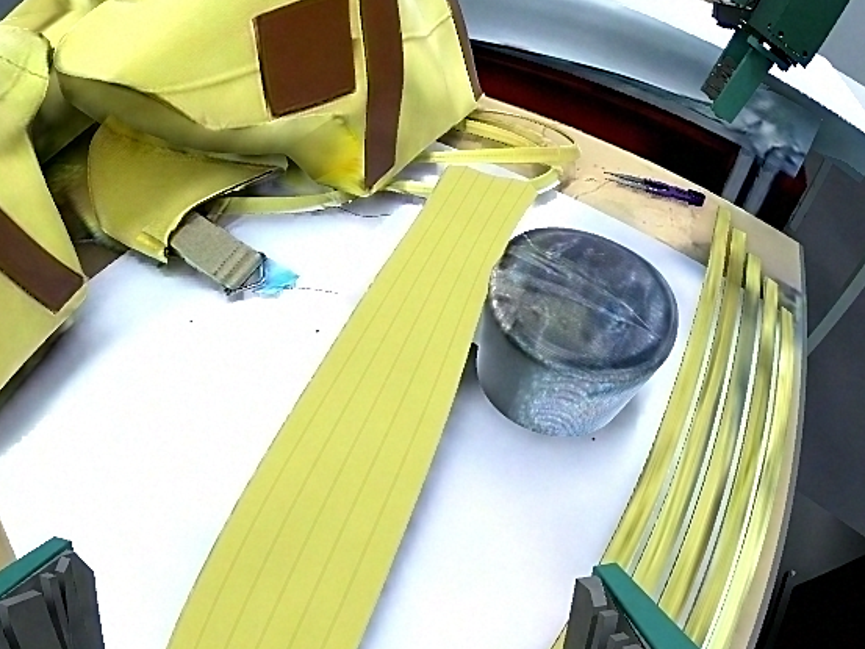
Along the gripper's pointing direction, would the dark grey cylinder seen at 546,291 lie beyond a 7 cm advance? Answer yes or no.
yes
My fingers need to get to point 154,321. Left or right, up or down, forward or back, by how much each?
Move the gripper 14.4 cm to the left, 3.8 cm up and 22.5 cm forward.
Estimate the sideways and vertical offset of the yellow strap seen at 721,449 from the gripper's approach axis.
To line the gripper up with the yellow strap seen at 721,449 in its own frame, it should move 20.2 cm to the right and 3.4 cm down.
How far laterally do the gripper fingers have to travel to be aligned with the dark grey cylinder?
It comes to 8.5 cm to the right.
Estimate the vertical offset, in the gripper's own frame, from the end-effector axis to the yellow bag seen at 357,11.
In the gripper's frame, the vertical correction needed to align with the yellow bag seen at 357,11 is 21.8 cm up.
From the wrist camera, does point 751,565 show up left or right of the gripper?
Right, as far as I can tell.
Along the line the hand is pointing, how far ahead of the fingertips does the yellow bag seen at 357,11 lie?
18.2 cm along the approach axis.
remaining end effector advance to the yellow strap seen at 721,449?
Still 16.1 cm.
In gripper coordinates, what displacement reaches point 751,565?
Using the gripper's own axes, the move from the fingertips to point 751,565 is 20.3 cm to the right, 8.8 cm down and 11.6 cm forward.
